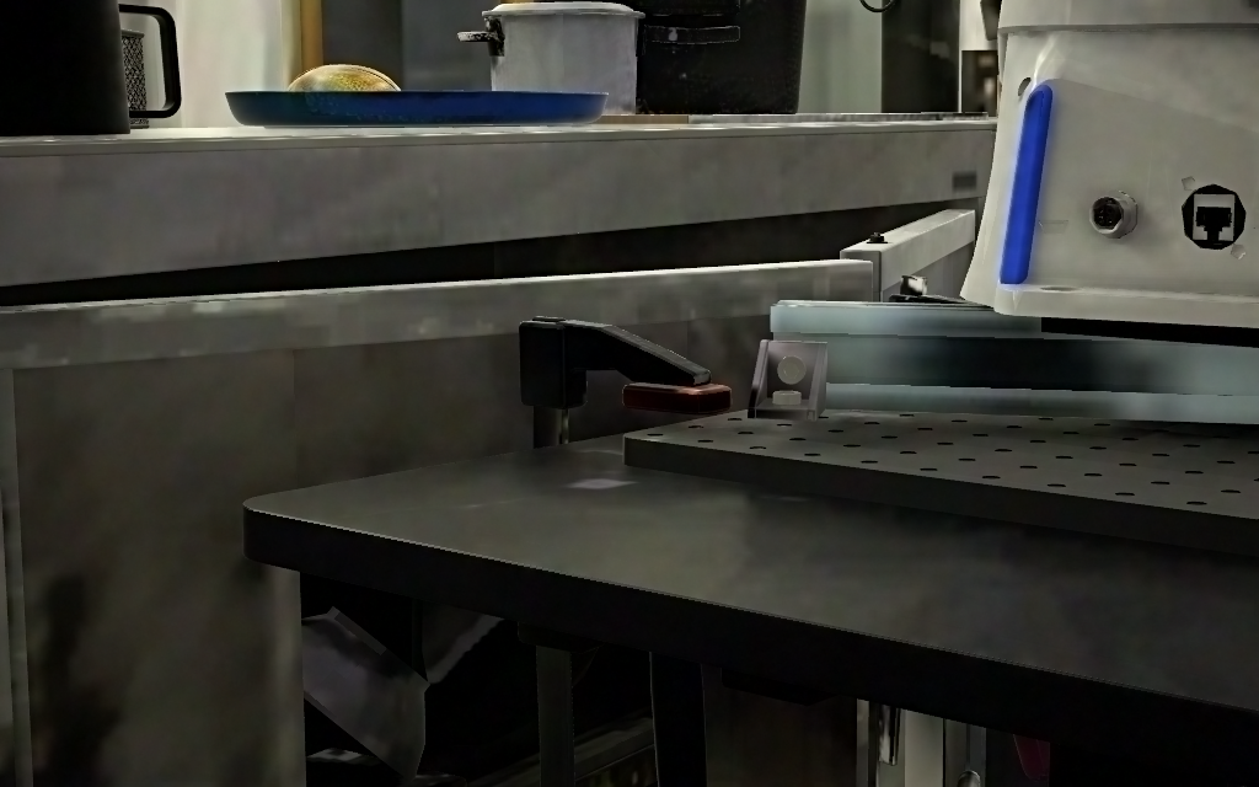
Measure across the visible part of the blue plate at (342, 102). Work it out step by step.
Actual size ≈ 23.4 cm
Edge pixels: (230, 109), (604, 109)
Size in pixels = 604 - 230 = 374 px
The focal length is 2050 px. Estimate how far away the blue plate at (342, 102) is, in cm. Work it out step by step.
Distance from the camera = focal length · actual size / size in pixels = 2050 · 23.4 / 374 = 128.3 cm
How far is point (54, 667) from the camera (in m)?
0.81
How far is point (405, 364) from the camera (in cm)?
88.1
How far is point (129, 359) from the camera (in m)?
0.81
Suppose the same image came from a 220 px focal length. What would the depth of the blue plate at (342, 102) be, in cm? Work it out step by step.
Distance from the camera = focal length · actual size / size in pixels = 220 · 23.4 / 374 = 13.8 cm
